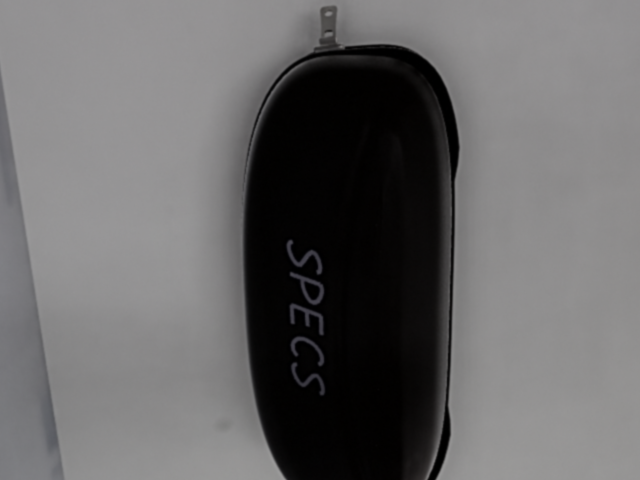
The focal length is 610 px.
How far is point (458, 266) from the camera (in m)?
0.234
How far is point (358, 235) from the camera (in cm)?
17.7
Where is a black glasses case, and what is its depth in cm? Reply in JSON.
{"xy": [387, 160], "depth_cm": 17.0}
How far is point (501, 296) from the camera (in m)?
0.236
